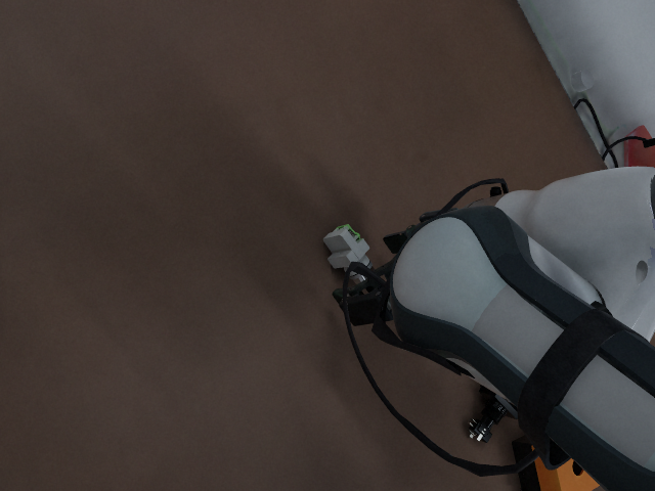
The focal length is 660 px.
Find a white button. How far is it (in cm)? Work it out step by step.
Position in the image: (343, 253)
Endpoints: (331, 254), (368, 245)
Apparent span = √((368 - 331)² + (254 - 245)²) = 38 px
True span ≈ 4.2 cm
Depth = focal length · true span / apparent span = 660 · 4.2 / 38 = 72.9 cm
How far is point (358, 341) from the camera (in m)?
0.72
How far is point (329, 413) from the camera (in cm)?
69.3
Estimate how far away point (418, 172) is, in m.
0.80
